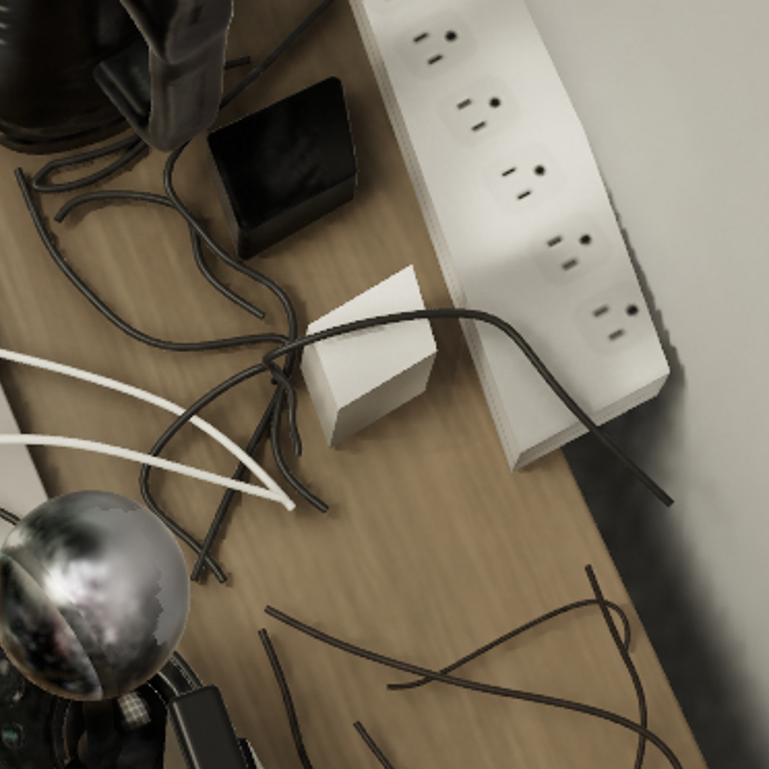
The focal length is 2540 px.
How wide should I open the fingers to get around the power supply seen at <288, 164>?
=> Probably around 6.6 centimetres.
